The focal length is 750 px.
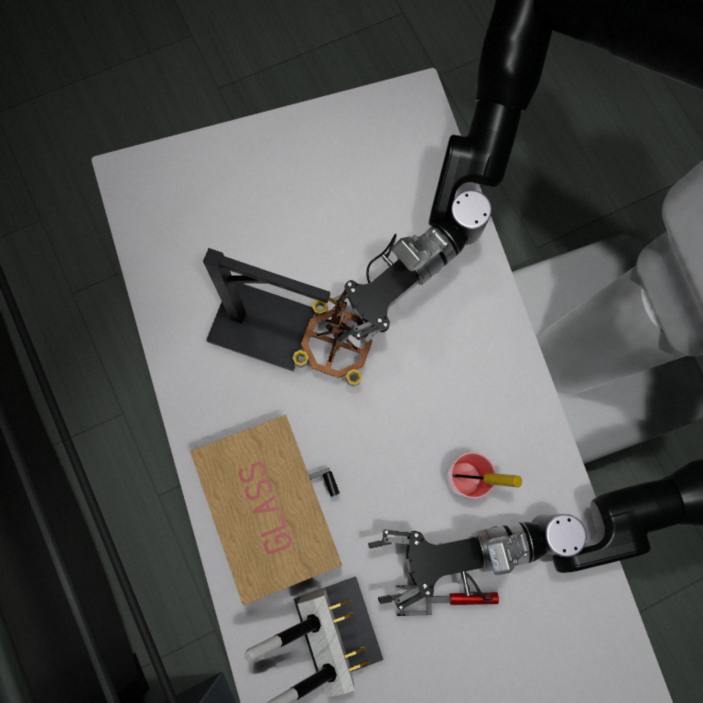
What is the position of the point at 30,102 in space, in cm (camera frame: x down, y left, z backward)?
(-70.9, 91.2, -213.2)

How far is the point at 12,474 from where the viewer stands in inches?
59.54

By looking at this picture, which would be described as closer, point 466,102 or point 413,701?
point 413,701

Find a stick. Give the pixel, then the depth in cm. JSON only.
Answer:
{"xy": [250, 653], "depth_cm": 91.1}

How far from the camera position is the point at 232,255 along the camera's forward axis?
1.262 m

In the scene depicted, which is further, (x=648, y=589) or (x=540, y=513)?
(x=648, y=589)

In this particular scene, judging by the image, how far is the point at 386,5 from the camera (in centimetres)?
223.9

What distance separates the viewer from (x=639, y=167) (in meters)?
2.142

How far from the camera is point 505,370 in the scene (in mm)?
1231

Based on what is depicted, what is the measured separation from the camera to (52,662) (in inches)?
51.77

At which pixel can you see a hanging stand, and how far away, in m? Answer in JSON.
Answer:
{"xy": [267, 315], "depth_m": 1.227}

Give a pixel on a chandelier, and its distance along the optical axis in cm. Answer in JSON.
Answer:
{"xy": [306, 354], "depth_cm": 116.1}

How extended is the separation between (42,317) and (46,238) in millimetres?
222

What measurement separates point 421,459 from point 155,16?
1.686 meters

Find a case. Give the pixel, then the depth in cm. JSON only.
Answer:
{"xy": [246, 513], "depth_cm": 105.5}

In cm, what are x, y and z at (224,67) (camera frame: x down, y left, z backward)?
(-82.4, 36.8, -217.6)

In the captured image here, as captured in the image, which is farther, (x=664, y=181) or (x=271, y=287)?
(x=664, y=181)

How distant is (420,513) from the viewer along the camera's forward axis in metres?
1.175

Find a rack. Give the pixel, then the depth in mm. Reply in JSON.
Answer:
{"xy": [351, 624], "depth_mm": 1127}

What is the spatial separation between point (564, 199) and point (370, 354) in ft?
3.729

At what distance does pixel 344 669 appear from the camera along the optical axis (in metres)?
0.991

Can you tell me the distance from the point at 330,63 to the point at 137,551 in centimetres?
145.4
